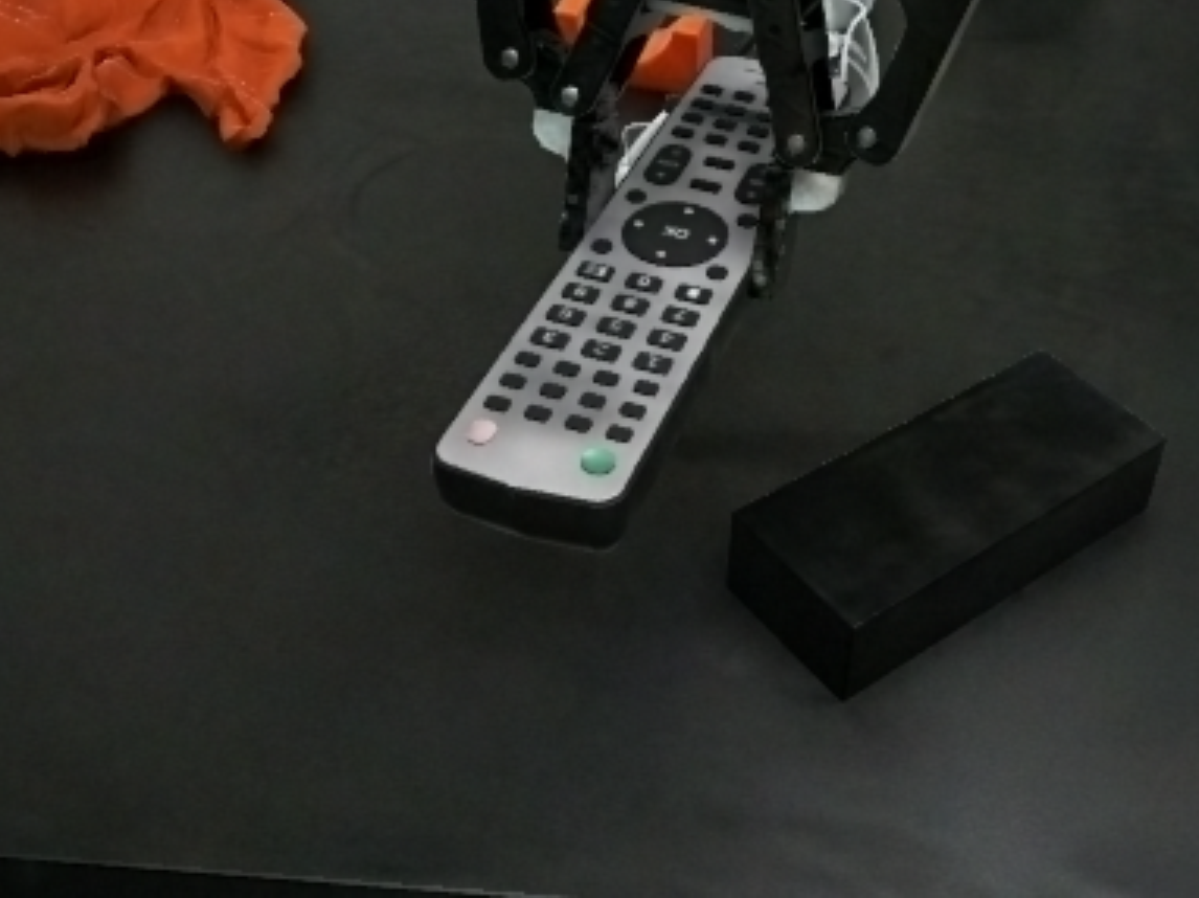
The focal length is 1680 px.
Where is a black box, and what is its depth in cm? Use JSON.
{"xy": [968, 485], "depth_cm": 47.9}
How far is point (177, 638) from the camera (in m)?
0.450
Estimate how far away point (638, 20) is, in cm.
44.0
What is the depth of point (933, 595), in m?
0.453
